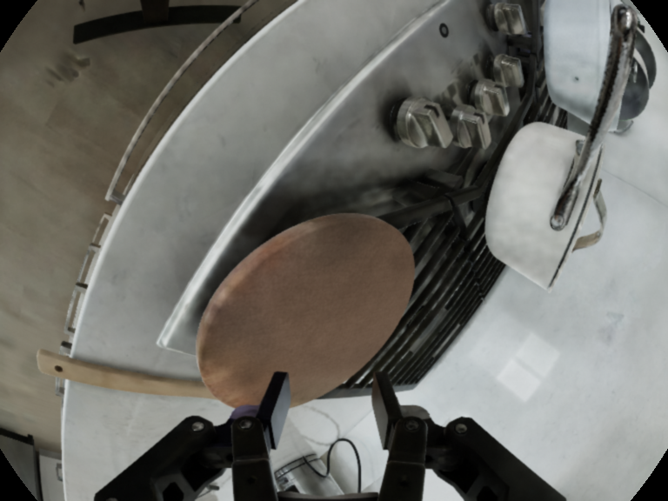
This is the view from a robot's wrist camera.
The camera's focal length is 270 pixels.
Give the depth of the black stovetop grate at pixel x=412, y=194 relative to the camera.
9.0 in
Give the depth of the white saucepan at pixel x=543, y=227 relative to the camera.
8.0 in
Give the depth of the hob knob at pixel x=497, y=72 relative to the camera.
8.8 in
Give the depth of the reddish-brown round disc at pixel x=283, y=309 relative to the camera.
5.9 in
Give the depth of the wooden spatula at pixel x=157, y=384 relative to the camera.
7.1 in
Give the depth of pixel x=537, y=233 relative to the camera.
8.3 in
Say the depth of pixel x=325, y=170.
7.4 in
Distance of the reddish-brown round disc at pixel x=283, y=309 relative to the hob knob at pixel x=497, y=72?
13.2 in
